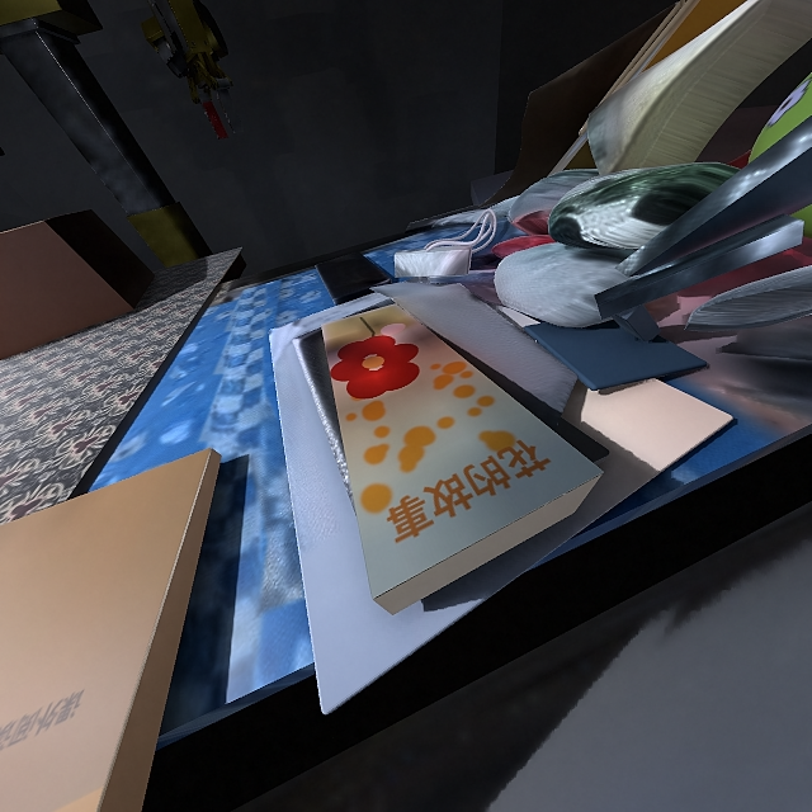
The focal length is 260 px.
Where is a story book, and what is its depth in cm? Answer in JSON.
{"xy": [496, 480], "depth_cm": 8.4}
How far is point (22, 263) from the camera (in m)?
0.314
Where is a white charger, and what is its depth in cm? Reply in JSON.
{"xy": [459, 258], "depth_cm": 25.9}
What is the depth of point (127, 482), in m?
0.149
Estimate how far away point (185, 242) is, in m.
0.990
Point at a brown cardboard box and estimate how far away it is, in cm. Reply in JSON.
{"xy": [75, 253], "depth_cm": 33.1}
